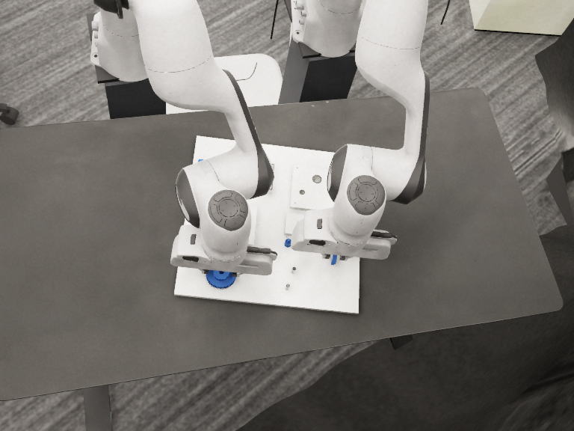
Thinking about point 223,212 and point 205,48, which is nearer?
point 205,48

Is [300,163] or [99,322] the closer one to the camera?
[99,322]

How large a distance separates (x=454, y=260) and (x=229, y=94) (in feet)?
2.240

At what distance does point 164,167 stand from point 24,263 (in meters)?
0.358

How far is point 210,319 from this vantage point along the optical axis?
1.446m

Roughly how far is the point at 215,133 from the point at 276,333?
1.610 ft

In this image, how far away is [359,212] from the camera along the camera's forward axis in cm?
124.3

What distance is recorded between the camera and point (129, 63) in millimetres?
1629

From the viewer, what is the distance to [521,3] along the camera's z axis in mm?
2736

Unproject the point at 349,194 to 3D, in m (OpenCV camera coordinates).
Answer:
(0.109, -0.036, 1.245)

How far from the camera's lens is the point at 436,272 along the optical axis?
5.113ft

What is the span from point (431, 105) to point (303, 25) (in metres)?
0.379

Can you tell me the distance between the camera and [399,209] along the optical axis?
1617 millimetres

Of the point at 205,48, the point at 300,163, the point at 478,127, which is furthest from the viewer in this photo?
the point at 478,127

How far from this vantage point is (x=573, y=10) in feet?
9.112

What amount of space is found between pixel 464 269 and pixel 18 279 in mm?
942

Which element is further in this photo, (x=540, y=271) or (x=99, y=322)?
(x=540, y=271)

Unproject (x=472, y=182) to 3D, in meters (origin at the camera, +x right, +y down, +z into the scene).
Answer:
(0.437, -0.076, 1.673)

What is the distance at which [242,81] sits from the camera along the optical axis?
235.4 cm

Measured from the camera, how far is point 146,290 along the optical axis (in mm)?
1455

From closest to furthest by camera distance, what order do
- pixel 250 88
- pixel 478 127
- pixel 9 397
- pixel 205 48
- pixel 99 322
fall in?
pixel 205 48, pixel 9 397, pixel 99 322, pixel 478 127, pixel 250 88

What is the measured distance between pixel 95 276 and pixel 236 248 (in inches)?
14.42

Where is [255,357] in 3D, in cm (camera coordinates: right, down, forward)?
(-6.4, 28.4, 142.4)
